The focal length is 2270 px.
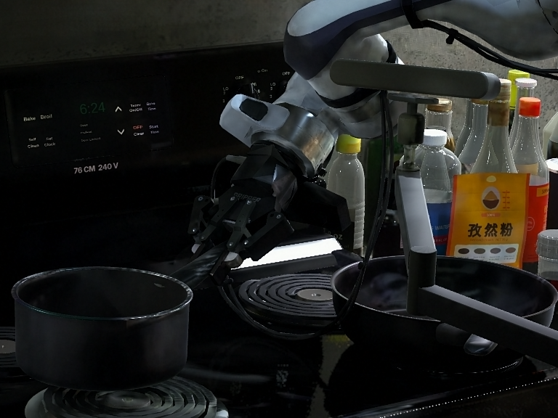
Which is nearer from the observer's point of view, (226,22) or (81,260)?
(81,260)

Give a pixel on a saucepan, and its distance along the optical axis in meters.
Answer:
(59, 343), 2.371 meters

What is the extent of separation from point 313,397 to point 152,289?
0.704ft

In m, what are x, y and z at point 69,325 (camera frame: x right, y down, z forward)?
(-0.218, 0.121, 2.362)

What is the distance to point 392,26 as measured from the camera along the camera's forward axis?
2.504 m

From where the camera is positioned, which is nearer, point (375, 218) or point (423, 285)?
point (423, 285)

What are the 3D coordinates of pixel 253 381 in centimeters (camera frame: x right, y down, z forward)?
(-2.9, 19.5, 256.1)

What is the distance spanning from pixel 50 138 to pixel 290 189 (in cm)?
34.9

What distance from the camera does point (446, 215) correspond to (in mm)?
3092

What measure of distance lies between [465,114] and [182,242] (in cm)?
60.2

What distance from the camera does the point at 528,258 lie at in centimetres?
317.4

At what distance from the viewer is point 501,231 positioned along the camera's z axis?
3077 mm

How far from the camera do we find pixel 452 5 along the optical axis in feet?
8.092

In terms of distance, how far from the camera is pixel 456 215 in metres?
3.053

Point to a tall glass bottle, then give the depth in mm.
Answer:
(494,158), 3085 mm

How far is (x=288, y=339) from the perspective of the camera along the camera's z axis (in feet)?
8.833

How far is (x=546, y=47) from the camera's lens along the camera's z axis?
96.75 inches

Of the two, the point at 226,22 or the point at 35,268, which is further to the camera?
the point at 226,22

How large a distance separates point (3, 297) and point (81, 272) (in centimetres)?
26.1
